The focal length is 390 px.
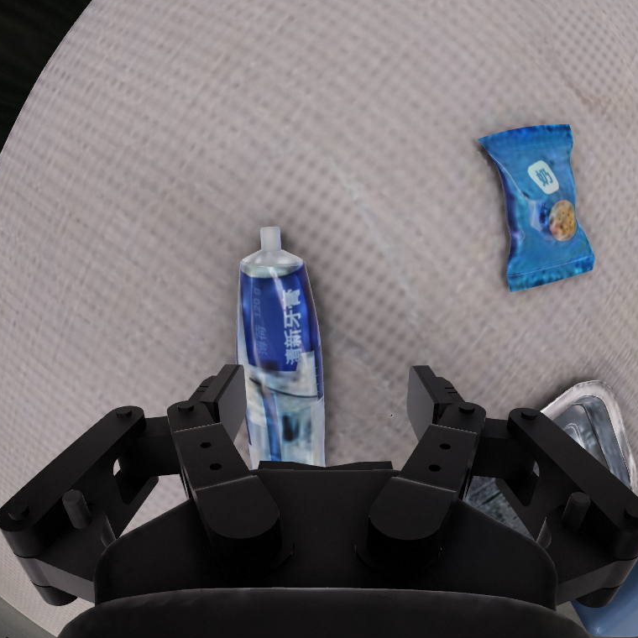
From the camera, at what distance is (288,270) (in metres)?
0.197

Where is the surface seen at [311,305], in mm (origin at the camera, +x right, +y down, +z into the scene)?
(-4, -8, 210)

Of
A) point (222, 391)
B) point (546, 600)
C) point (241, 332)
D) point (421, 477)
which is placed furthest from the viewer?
point (241, 332)

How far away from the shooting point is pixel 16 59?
378 millimetres

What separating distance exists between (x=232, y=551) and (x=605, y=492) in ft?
0.249

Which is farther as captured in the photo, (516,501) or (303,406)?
(303,406)

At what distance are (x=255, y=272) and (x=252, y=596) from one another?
0.179m

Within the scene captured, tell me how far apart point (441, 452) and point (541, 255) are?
7.17 inches

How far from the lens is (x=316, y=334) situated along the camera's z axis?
213 mm

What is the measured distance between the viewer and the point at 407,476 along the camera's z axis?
0.069m

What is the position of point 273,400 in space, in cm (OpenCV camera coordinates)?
(-2.7, 4.7, 21.8)

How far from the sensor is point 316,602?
23mm

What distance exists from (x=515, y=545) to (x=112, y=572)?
0.070 m

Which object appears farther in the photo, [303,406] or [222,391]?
[303,406]

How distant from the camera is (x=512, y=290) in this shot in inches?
8.56

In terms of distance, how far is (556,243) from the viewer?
20.0 cm

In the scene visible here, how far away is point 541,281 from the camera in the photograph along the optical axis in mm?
216

